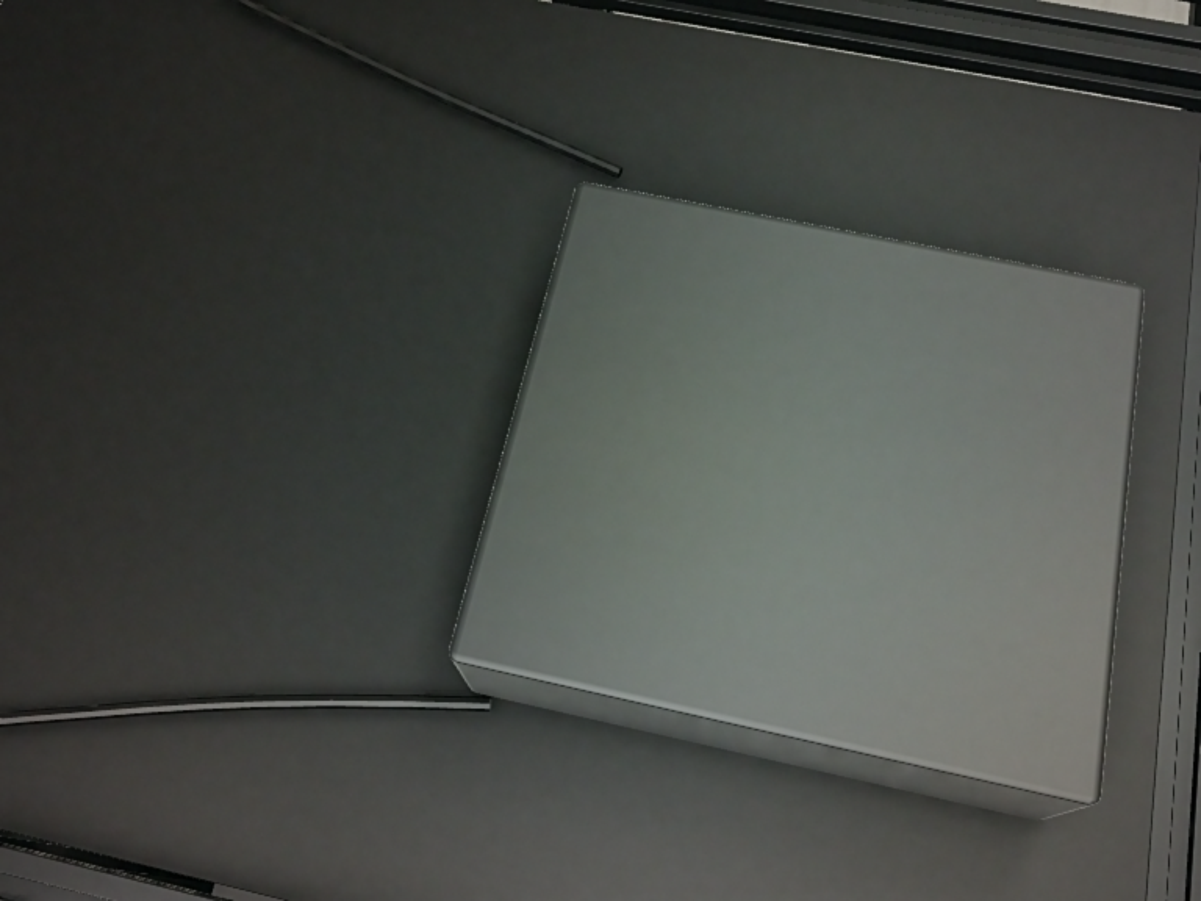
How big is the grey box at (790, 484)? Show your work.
Physical size ≈ 25.9 cm
Edges: (511, 421), (1121, 560)
Apparent size = √((1121 - 511)² + (560 - 421)²) = 626 px
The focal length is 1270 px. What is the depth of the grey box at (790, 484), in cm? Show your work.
Distance from the camera = focal length × physical size / apparent size = 1270 × 25.9 / 626 = 52.5 cm
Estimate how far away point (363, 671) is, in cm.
58.0
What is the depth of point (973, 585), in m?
0.517
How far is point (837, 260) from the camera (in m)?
0.572
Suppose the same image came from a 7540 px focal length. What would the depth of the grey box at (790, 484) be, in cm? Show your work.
Distance from the camera = focal length × physical size / apparent size = 7540 × 25.9 / 626 = 312.0 cm
